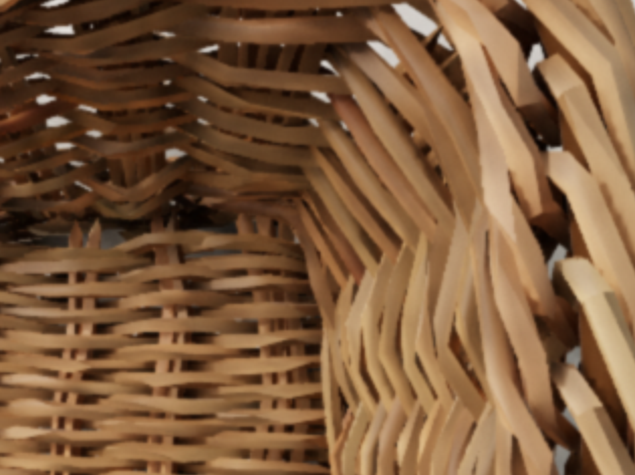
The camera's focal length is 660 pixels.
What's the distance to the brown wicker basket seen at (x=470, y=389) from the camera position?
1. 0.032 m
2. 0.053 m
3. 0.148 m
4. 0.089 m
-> 4
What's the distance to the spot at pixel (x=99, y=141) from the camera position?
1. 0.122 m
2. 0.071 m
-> 1
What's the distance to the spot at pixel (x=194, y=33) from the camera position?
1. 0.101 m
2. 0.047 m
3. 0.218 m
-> 1
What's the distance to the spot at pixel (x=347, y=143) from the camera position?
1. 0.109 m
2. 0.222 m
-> 1
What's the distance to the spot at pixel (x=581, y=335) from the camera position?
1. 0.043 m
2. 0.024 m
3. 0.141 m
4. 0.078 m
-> 4
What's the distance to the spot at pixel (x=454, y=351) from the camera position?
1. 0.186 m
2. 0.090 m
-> 2
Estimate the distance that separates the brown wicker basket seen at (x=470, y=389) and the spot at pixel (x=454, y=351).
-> 0.005 m
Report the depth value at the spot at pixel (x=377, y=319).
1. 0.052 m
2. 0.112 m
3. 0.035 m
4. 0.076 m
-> 2
